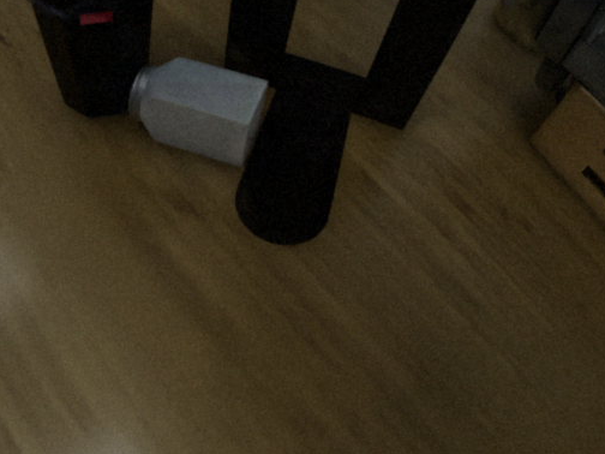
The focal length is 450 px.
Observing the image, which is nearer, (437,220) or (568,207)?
(437,220)

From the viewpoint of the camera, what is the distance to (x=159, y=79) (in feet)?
0.68

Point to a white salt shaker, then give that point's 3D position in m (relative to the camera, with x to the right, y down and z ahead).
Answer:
(214, 125), at (-0.042, -0.049, 0.208)

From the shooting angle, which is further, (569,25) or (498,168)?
(498,168)

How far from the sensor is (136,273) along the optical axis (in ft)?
0.62

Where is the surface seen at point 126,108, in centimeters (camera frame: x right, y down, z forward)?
(-9.8, -6.7, 23.1)

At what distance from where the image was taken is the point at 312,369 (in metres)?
0.19

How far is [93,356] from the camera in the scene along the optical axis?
0.17m

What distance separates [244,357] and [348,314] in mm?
53

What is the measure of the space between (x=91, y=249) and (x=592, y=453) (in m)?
0.28

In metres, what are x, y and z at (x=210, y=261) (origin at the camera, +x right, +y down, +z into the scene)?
(-0.042, 0.016, 0.201)

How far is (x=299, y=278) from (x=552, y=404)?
15.4 centimetres

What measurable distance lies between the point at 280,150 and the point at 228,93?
4.6cm

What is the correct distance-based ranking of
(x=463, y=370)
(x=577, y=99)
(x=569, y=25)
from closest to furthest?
1. (x=463, y=370)
2. (x=569, y=25)
3. (x=577, y=99)

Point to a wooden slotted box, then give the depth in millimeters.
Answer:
[580,113], 255 millimeters

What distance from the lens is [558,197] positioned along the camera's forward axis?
0.28 m

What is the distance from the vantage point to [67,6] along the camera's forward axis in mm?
155

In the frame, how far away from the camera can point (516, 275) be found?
0.777 feet

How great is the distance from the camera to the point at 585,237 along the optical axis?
0.27m
